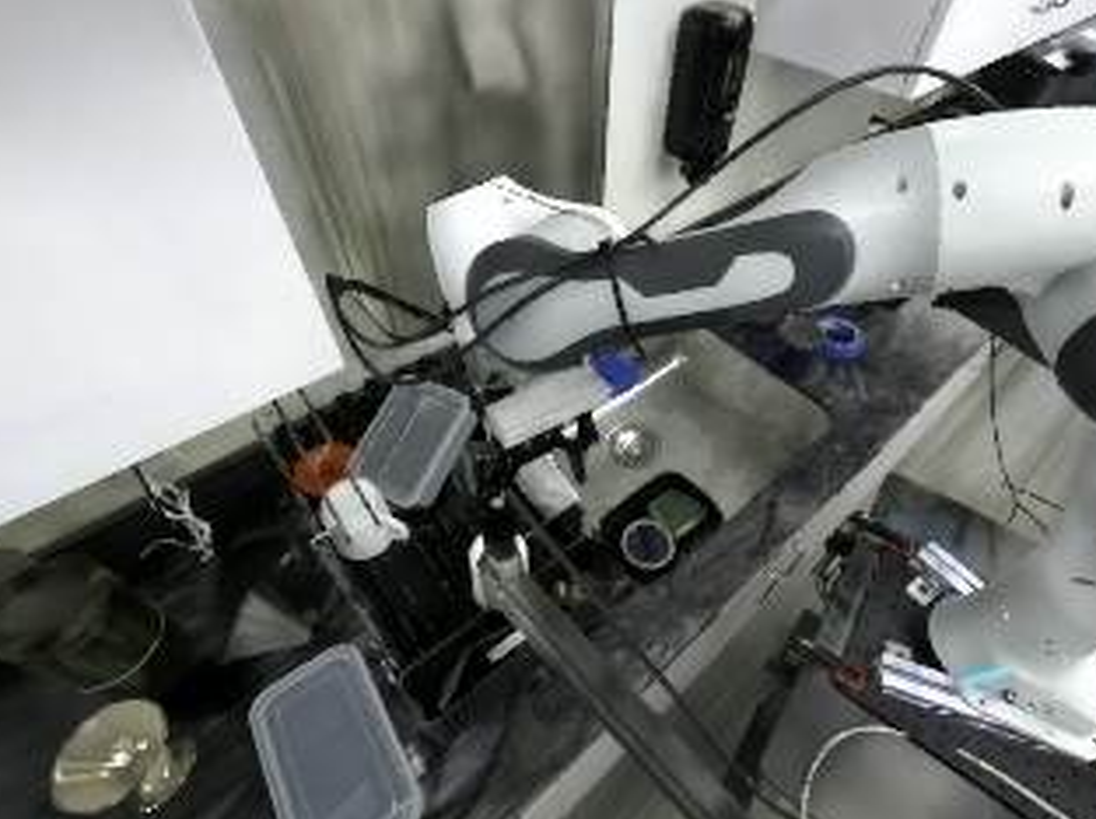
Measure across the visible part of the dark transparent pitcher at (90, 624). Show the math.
Actual size ≈ 12.9 cm
Opposite edges: (67, 685), (110, 574)
Apparent size = sqrt((110 - 67)^2 + (685 - 574)^2) = 119 px
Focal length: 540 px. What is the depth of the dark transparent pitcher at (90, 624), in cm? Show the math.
Depth = focal length * actual size / apparent size = 540 * 12.9 / 119 = 58.5 cm
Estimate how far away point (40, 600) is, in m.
0.562
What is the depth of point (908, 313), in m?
1.247
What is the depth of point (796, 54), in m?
0.989
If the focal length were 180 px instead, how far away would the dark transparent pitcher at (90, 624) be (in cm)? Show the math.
Depth = focal length * actual size / apparent size = 180 * 12.9 / 119 = 19.5 cm
